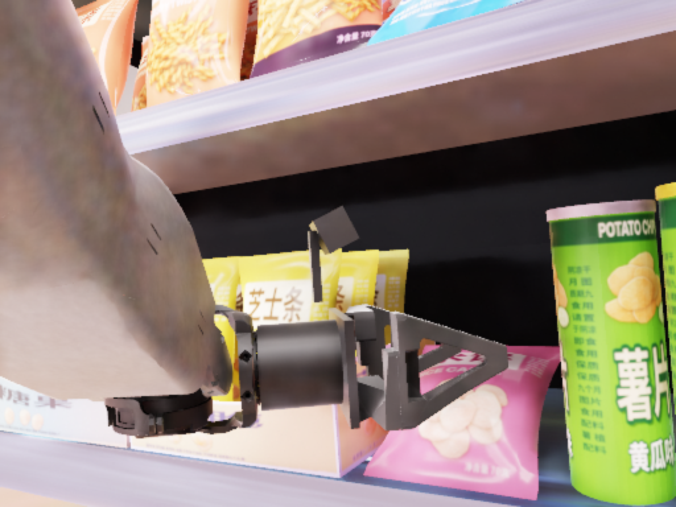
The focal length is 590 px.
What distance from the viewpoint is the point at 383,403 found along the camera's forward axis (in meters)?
0.342

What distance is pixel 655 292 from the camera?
1.325 ft

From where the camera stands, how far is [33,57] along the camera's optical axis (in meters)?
0.182

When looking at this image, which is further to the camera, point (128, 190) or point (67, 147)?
point (128, 190)

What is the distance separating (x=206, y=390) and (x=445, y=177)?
1.699 feet

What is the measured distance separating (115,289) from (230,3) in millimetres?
442

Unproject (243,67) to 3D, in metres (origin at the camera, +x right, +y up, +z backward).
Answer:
(-0.114, 0.223, -0.712)

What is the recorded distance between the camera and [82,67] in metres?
0.207

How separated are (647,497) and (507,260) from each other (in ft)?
1.287

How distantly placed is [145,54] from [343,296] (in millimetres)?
503

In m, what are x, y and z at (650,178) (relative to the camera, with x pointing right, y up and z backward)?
(0.355, 0.085, -0.672)

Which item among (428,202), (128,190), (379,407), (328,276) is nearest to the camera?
(128,190)

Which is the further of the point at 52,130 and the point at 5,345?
the point at 5,345

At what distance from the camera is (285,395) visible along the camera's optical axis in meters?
0.376

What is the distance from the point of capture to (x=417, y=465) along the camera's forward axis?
18.57 inches

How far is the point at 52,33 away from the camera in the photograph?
0.188 metres

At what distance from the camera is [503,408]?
46.8 centimetres
